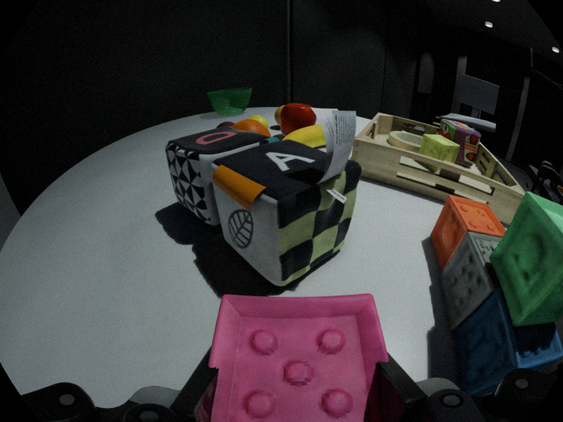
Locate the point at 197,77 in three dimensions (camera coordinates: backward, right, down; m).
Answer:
(-0.809, -0.375, -0.589)

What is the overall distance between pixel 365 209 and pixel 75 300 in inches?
12.25

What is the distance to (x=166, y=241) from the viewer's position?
0.195 m

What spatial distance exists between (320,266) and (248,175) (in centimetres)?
9.5

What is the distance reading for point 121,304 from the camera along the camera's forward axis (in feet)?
0.440

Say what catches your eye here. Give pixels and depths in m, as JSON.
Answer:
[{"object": "green bowl", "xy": [227, 100], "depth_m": 0.603}]

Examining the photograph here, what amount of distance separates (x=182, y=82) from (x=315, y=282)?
0.974 meters

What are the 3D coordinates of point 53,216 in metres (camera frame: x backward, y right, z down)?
(-0.227, -0.379, 0.010)

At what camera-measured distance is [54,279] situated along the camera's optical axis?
0.138 m

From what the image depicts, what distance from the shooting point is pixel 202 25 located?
684 mm

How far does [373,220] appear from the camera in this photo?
0.722 feet

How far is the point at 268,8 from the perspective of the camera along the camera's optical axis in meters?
0.824

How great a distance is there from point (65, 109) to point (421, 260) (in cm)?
105.2

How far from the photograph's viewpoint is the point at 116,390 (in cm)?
7.9

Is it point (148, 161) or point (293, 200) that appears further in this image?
point (148, 161)

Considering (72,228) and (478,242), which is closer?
(478,242)

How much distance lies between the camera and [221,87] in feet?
3.008

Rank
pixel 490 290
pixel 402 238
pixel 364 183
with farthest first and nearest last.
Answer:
pixel 364 183
pixel 402 238
pixel 490 290
